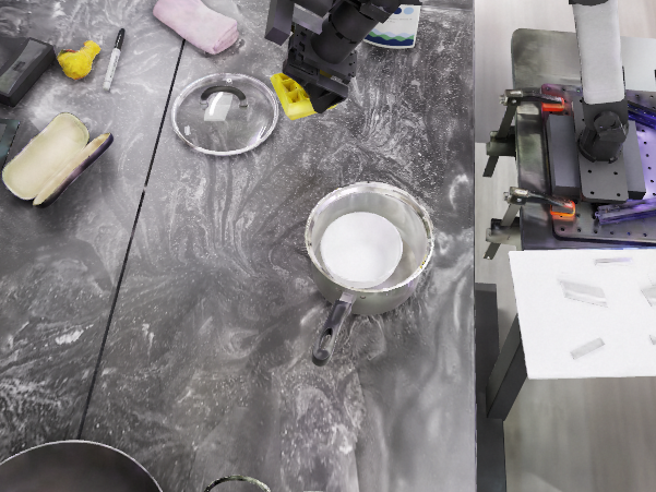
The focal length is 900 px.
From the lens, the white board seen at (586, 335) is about 1.2 m away.
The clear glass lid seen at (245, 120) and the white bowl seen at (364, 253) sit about 0.3 m from each other.
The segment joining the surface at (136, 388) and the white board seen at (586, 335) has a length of 0.6 m.
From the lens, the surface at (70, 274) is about 1.3 m away.
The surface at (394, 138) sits 1.5 m from the camera.
